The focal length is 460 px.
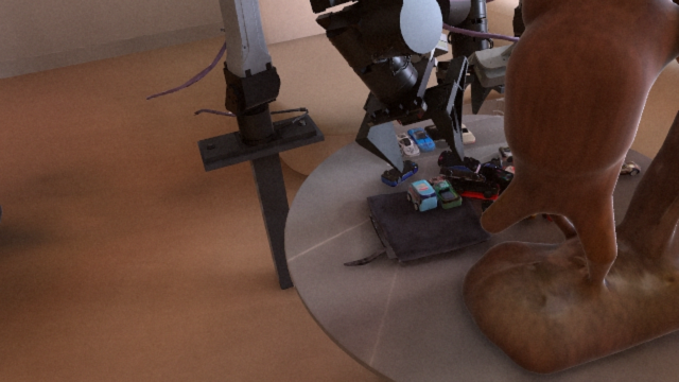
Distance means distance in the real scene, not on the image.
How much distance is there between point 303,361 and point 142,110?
1.445m

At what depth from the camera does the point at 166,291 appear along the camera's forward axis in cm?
111.0

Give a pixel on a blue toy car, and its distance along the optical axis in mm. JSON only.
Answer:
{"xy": [392, 180], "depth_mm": 700}

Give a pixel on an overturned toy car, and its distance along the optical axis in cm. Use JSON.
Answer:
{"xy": [489, 192], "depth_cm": 65.6}

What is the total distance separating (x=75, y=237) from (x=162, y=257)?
303 millimetres

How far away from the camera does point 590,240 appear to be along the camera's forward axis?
39.6 cm

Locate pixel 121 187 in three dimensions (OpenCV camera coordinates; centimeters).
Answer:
(-70.8, -1.2, 148.9)

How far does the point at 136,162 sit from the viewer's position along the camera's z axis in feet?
5.268

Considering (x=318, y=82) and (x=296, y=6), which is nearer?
(x=318, y=82)

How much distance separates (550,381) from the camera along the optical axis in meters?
0.448

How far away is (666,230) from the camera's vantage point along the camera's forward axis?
44.4 cm

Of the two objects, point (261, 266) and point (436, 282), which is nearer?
point (436, 282)

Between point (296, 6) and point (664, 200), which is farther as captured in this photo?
point (296, 6)

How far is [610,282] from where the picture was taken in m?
0.445

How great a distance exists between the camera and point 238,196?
139.6cm

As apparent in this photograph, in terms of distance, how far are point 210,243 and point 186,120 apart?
0.786m

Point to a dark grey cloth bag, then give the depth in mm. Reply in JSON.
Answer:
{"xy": [435, 224], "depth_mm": 634}

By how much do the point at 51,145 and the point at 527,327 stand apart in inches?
73.42

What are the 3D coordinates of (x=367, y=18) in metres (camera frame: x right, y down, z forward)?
(0.028, -0.171, 0.456)

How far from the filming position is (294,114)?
47.60 inches
